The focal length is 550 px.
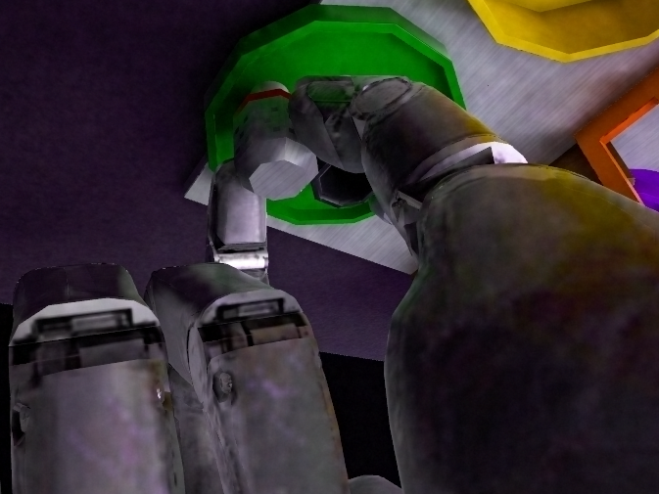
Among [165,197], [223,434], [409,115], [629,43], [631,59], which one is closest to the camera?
[223,434]

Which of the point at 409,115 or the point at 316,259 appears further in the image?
the point at 316,259

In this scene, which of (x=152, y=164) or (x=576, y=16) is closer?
(x=576, y=16)

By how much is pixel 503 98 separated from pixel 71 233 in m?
0.152

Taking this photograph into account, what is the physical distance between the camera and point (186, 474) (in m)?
0.092

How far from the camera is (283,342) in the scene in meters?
0.068

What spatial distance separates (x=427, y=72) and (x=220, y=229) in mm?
70

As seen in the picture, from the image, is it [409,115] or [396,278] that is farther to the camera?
[396,278]

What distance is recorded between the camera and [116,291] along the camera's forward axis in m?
0.065

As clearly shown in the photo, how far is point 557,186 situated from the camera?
6.7cm

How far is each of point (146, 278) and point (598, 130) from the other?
0.569 feet

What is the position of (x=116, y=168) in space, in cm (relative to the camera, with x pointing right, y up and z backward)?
(-6.7, 2.5, -17.5)

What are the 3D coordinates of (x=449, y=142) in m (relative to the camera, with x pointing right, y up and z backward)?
(0.019, 0.017, -0.086)

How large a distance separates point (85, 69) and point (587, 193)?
5.22 inches

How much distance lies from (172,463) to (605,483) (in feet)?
0.124

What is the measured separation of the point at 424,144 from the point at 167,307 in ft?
0.157

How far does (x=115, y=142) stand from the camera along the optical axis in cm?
16.7

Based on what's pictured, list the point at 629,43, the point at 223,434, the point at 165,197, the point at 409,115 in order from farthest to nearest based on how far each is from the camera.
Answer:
the point at 165,197, the point at 629,43, the point at 409,115, the point at 223,434

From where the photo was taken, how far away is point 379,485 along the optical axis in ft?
0.313

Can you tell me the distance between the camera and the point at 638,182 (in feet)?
0.659

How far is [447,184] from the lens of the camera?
7.9 centimetres

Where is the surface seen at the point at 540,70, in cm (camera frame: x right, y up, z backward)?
(6.1, 5.1, -15.8)

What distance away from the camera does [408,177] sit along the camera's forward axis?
0.086 metres
